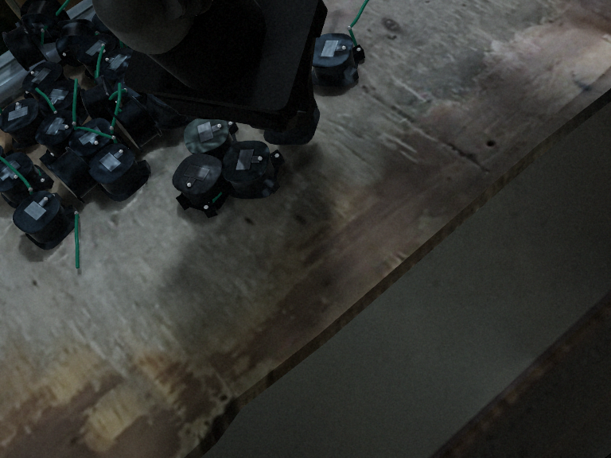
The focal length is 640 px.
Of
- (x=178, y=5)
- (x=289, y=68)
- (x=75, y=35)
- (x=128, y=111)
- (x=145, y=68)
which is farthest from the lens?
(x=75, y=35)

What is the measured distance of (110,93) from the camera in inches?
19.57

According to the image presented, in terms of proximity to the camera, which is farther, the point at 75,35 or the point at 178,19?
the point at 75,35

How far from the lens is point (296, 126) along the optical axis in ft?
1.282

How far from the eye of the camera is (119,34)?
9.42 inches

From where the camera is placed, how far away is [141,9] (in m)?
0.223

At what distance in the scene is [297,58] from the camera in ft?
1.029

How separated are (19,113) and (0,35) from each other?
18.7 cm

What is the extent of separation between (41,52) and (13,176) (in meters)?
0.131

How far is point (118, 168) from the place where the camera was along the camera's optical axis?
1.490ft

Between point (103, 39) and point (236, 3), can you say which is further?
point (103, 39)

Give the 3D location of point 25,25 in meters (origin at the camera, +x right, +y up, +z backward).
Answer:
(-0.237, 0.173, -0.543)

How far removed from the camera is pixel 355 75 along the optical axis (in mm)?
471

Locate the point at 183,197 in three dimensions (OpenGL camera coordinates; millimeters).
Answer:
(-84, 22, -443)

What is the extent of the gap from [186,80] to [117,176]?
0.153m

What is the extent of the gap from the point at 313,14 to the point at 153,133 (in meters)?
0.208

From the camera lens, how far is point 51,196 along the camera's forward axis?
17.91 inches
